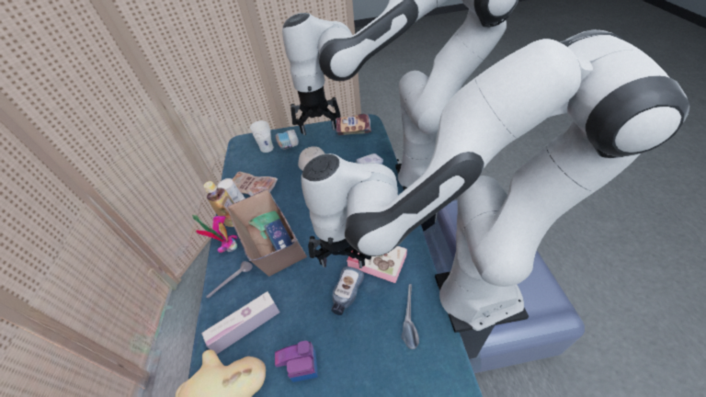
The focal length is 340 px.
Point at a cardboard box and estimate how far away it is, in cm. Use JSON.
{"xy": [249, 210], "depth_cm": 117.8}
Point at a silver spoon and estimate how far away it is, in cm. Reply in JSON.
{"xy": [411, 334], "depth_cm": 90.6}
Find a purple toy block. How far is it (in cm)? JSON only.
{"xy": [296, 374], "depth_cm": 82.3}
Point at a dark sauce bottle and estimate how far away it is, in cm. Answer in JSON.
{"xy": [355, 278], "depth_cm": 99.8}
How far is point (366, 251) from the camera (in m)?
0.57
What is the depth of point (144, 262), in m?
1.69
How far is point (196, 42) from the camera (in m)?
1.50
